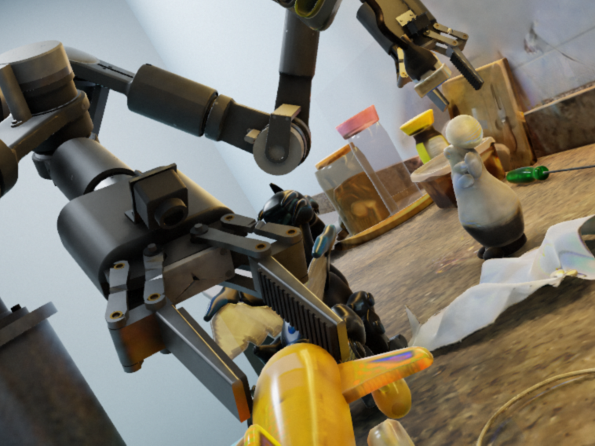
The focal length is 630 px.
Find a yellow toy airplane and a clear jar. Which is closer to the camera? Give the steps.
Yellow toy airplane: pixel (289, 383), depth ≈ 23.9 cm
Clear jar: pixel (386, 180), depth ≈ 116.4 cm
Comparison: 23.9 < 116.4
Answer: yellow toy airplane
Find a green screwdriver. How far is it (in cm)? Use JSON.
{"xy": [541, 174], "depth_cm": 84.0}
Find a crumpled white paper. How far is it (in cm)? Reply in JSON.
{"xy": [494, 294], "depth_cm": 48.9}
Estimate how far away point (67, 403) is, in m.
0.658
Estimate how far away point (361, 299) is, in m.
0.528
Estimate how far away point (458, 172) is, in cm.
63.9
